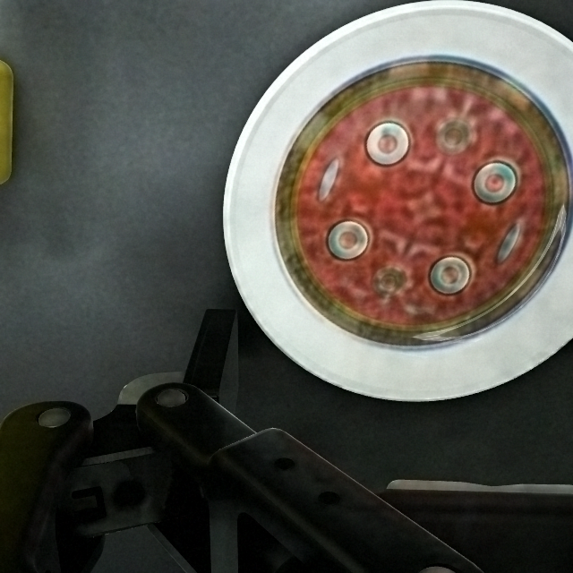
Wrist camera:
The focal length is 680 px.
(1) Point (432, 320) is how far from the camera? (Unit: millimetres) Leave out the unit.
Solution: 162
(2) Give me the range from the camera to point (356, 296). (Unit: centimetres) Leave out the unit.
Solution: 16.0
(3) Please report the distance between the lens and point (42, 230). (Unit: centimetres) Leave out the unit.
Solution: 16.1
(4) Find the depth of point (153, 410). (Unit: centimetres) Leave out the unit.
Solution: 11.1
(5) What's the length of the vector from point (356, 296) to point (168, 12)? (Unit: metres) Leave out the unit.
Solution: 0.075
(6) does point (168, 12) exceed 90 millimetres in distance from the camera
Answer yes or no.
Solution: yes
